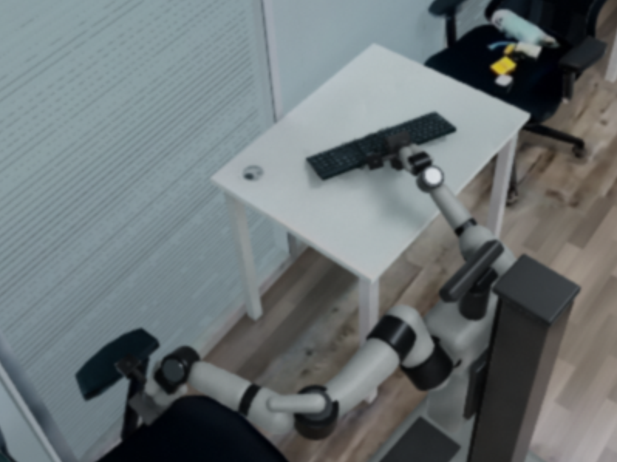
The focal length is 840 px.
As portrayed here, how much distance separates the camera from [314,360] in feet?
9.682

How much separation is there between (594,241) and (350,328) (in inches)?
39.51

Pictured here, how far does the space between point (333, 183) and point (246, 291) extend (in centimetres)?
66.5

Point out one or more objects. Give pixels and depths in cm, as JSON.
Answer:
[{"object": "pale mint cylinder", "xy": [506, 25], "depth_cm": 332.2}]

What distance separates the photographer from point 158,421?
91.85 inches

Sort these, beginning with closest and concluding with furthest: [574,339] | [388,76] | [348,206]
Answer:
1. [348,206]
2. [388,76]
3. [574,339]

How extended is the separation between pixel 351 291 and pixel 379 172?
77.4cm

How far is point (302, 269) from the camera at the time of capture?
10.524 feet

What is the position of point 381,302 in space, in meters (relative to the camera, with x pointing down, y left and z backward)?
(0.260, -0.266, -3.093)

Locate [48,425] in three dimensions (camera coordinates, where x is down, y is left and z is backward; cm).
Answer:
(55.5, 74.1, -240.1)

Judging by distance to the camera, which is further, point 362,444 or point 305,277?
point 305,277

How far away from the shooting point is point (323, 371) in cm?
292.2

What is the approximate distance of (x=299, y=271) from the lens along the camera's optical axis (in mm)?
3204

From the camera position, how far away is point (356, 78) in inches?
108.20

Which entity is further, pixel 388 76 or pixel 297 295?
pixel 297 295

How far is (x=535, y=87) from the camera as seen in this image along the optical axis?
314.7 centimetres

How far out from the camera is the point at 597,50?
117.23 inches

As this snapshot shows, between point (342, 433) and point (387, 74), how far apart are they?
3.887 feet
